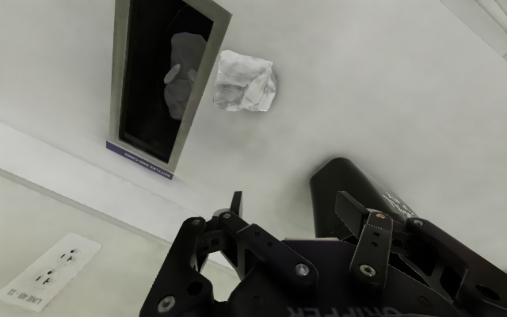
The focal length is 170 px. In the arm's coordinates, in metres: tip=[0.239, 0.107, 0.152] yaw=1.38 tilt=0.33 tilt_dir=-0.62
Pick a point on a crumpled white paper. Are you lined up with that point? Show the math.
Crumpled white paper: pixel (247, 73)
Where the gripper would land: (284, 127)
Error right in the picture ≈ -0.056 m
Error up in the picture ≈ 0.098 m
Picture right, in the arm's axes = (cos(yaw), sin(yaw)) = (cos(1.38), sin(1.38)) = (0.190, 0.982)
Picture up, in the arm's axes = (-sin(yaw), cos(yaw)) = (-0.982, 0.190)
Move = error right × picture right + error up × picture up = -0.056 × (0.190, 0.982) + 0.098 × (-0.982, 0.190) = (-0.107, -0.036) m
New position = tip + move = (0.239, 0.107) + (-0.107, -0.036) = (0.132, 0.071) m
Length of the move = √((-0.107)² + (-0.036)²) = 0.113 m
Lined up (within 0.02 m)? 0.113 ≥ 0.02, so no
